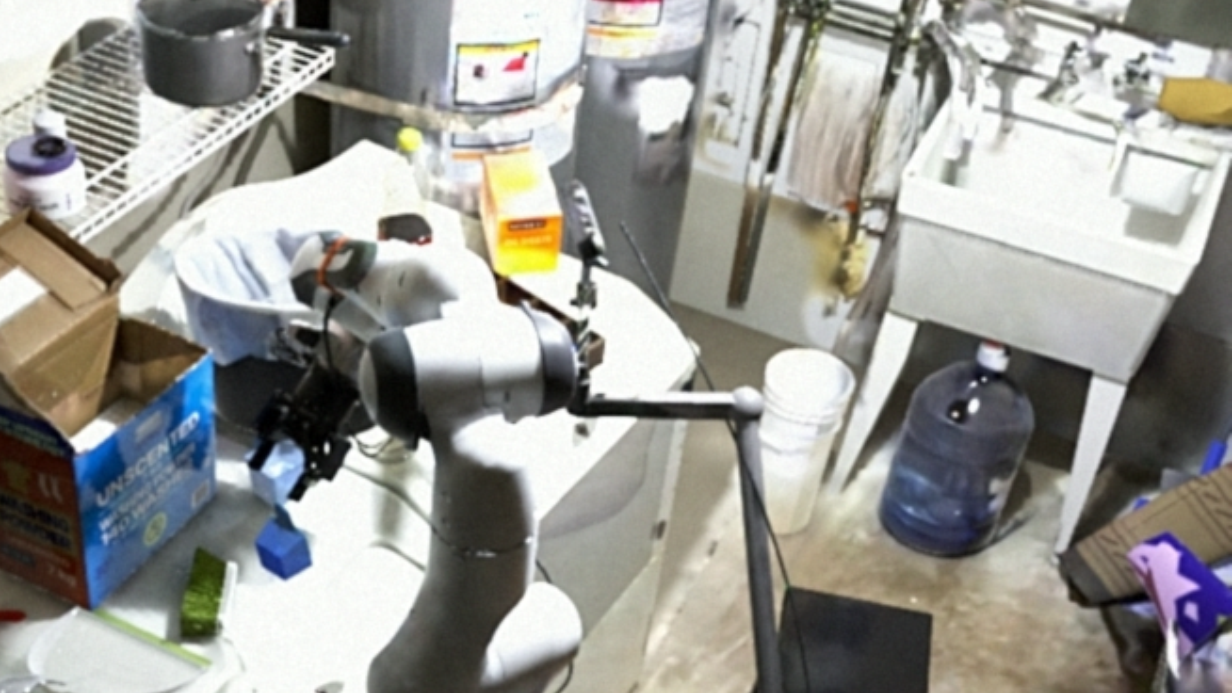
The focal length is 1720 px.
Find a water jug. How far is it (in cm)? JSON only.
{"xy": [971, 439], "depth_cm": 359.8}
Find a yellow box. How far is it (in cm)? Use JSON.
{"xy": [518, 177], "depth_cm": 289.8}
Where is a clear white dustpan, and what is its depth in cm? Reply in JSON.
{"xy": [110, 682], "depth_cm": 212.5}
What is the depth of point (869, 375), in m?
3.71
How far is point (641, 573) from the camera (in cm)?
313.5
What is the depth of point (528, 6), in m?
2.98
